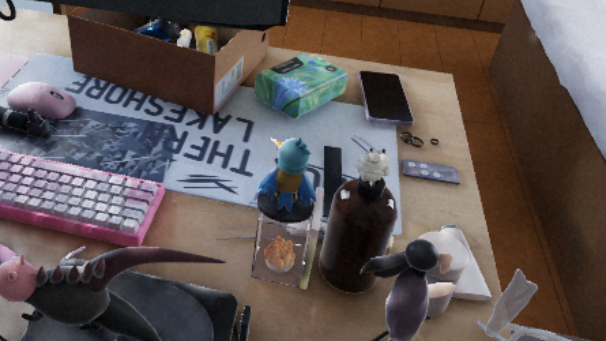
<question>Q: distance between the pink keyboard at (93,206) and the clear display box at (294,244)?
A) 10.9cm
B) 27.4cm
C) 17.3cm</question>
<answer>B)</answer>
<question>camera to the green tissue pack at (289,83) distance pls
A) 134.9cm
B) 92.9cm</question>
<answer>B)</answer>
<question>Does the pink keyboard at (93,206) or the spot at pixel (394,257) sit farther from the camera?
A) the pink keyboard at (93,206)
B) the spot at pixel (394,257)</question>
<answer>A)</answer>
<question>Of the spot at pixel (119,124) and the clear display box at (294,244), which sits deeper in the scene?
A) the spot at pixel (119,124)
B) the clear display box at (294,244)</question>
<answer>A)</answer>
